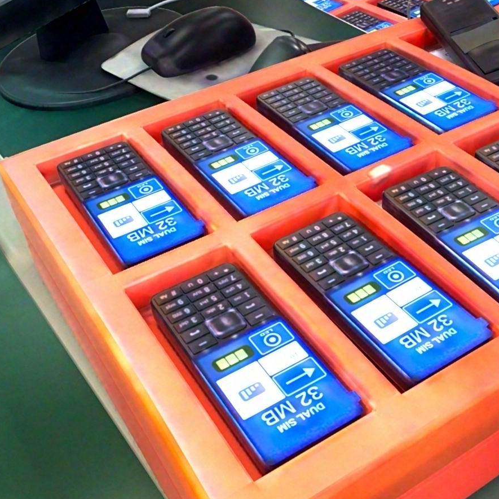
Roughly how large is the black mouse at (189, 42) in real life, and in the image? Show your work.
Physical size ≈ 10.9 cm
Opposite edges: (142, 60), (249, 20)
Size in pixels = √((249 − 142)² + (60 − 20)²) = 114 px
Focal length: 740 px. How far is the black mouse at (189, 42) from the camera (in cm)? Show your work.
Depth = focal length × physical size / size in pixels = 740 × 10.9 / 114 = 70.8 cm
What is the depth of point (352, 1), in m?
0.925
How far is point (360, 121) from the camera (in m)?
0.470
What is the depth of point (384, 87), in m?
0.501
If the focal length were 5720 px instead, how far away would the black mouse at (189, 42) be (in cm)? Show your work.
Depth = focal length × physical size / size in pixels = 5720 × 10.9 / 114 = 546.9 cm
